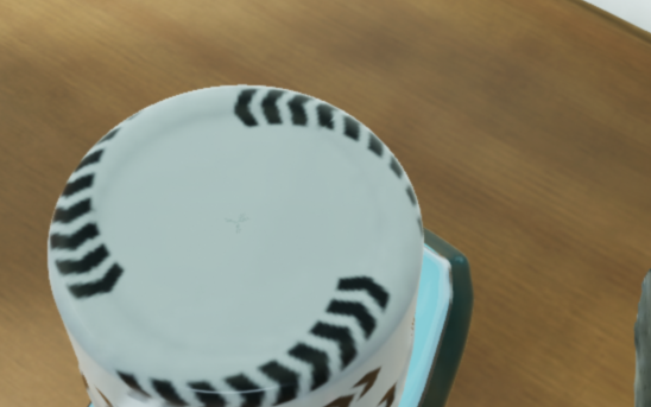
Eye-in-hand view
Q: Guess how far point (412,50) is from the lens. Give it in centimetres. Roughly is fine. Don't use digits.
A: Thirty-two centimetres.
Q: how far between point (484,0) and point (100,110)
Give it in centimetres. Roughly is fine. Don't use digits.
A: Fifteen centimetres.
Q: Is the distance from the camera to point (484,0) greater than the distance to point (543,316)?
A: Yes.
